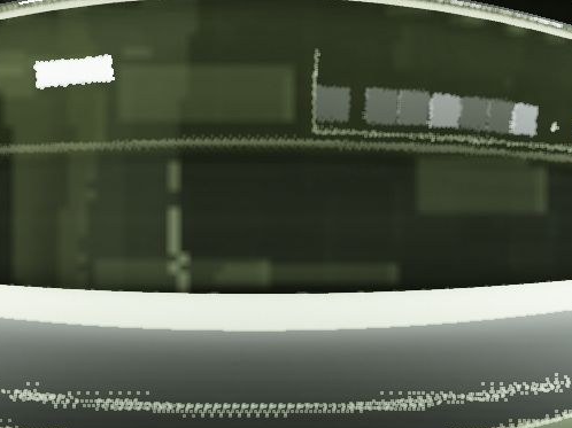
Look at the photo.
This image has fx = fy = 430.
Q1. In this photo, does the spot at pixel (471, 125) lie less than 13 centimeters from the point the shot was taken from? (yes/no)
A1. Yes.

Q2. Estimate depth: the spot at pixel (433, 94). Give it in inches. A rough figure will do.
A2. 3 inches.

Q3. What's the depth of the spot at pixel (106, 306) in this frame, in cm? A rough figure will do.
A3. 6 centimeters.

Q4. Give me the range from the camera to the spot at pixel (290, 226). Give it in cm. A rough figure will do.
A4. 8 centimeters.

